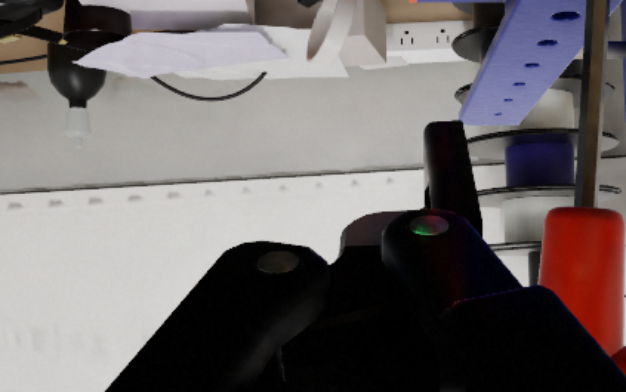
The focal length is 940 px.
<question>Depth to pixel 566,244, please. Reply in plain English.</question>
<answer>16.5 cm from the camera.</answer>
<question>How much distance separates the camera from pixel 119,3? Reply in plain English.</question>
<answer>The depth is 107.8 cm.</answer>
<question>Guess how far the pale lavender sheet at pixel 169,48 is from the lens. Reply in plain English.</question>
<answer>That's 114.4 cm.</answer>
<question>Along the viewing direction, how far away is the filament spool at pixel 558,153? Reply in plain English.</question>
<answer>Somewhere near 112.8 cm.</answer>
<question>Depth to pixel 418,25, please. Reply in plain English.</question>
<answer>Somewhere near 132.0 cm.</answer>
